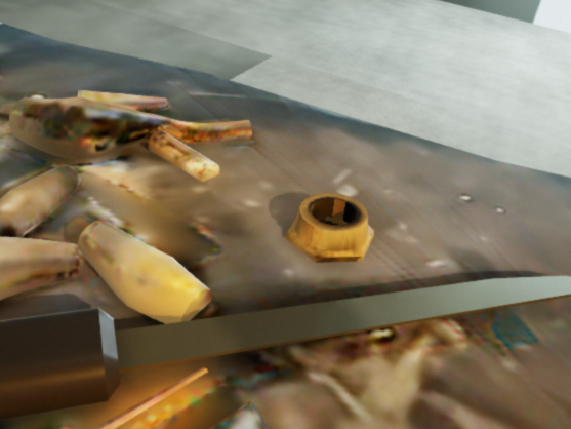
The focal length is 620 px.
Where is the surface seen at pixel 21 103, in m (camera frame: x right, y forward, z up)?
(-0.100, 0.231, 0.042)

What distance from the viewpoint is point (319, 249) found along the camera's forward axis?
0.610 ft

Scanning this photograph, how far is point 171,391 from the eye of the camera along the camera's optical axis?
5.52 inches

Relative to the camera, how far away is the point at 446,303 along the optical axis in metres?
0.164

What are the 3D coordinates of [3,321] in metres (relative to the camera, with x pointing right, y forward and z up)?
(-0.063, 0.136, -0.024)

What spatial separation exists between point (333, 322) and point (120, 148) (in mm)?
120

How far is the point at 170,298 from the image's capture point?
0.156 m

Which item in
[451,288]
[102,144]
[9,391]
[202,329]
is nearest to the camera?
[9,391]

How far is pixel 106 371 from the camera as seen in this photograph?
0.130 meters

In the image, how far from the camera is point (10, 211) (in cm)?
18.0

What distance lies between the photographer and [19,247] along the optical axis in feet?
0.534

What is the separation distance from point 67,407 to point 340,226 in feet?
0.301

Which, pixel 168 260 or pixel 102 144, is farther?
pixel 102 144

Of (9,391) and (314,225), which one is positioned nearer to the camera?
(9,391)

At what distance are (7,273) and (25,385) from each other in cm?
4.3

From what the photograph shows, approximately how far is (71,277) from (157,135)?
79 millimetres

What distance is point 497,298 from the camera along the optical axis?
0.168 meters
